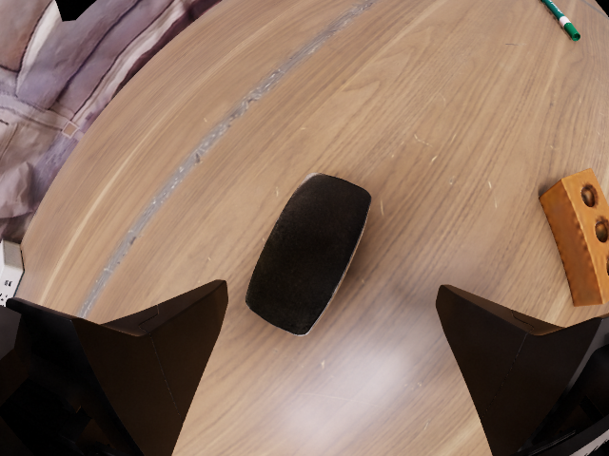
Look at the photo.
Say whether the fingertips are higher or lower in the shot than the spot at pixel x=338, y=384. Higher
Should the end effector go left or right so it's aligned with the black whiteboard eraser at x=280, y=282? Left
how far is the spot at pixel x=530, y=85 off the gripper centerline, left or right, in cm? 23.1cm to the right
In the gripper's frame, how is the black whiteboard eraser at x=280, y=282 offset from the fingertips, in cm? 3.1cm to the left, then 3.1cm down, then 7.2cm forward
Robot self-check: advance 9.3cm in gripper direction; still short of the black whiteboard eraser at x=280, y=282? No
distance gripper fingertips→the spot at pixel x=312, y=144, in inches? 6.7in
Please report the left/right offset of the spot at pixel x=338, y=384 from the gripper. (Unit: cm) 1.1cm to the right
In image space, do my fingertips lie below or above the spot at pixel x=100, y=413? Above
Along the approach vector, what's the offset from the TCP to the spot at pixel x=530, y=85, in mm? 156mm
